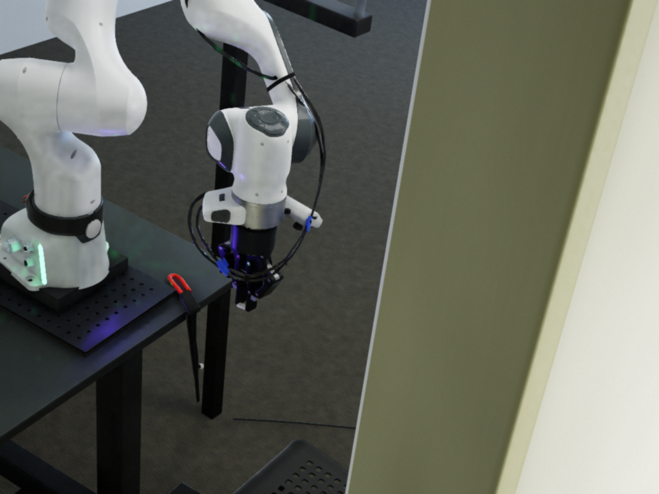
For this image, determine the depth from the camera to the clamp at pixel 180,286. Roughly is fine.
Its depth is about 6 feet.

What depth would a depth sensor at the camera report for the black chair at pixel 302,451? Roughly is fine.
The depth is 7 feet.

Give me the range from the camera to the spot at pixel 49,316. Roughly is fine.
Somewhere near 6 feet.

